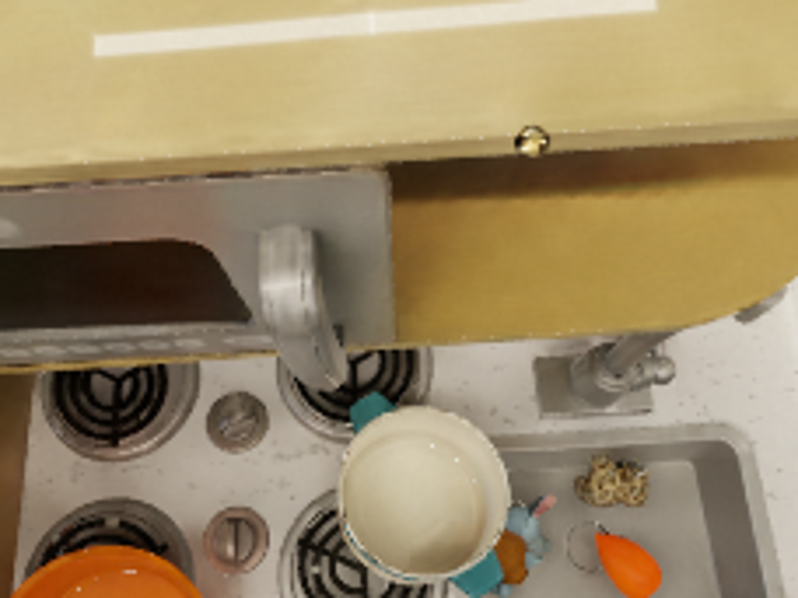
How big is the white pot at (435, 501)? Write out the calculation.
True size ≈ 13.0 cm
Opposite edges: (409, 583), (442, 409)
Apparent size = √((442 − 409)² + (583 − 409)²) = 177 px
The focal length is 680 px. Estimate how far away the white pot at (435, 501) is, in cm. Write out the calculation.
Depth = focal length × true size / apparent size = 680 × 13.0 / 177 = 49.9 cm
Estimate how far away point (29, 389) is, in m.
0.585
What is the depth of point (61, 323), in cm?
30.1
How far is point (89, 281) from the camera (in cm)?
25.8
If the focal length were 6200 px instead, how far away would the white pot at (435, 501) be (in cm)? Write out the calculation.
Depth = focal length × true size / apparent size = 6200 × 13.0 / 177 = 455.4 cm
